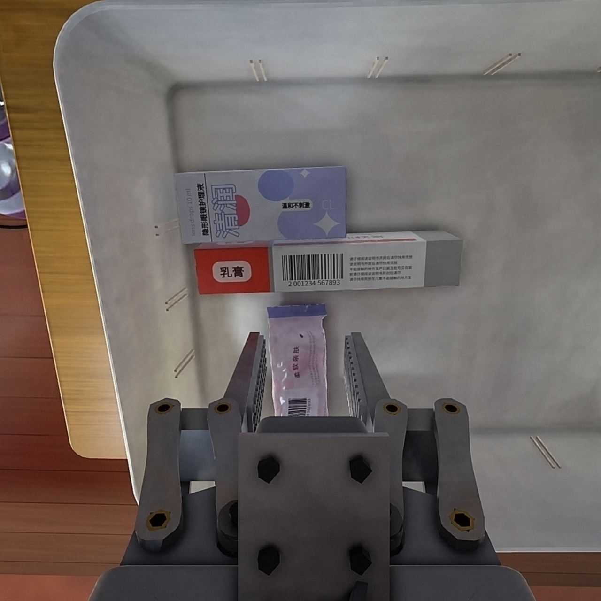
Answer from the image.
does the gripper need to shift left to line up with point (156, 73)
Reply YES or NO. YES
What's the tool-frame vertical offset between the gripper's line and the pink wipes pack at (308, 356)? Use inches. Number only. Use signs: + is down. 0.8
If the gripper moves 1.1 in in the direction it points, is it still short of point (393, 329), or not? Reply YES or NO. YES
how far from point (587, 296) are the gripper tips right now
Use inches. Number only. 7.4
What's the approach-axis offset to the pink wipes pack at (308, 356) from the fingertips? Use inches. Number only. 1.1
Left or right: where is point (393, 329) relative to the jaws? right
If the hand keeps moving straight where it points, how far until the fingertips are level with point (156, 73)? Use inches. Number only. 2.0
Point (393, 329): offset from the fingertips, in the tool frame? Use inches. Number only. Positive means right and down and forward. 2.3, 0.7, 2.3
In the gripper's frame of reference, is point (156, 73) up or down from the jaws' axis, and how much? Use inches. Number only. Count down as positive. -4.9
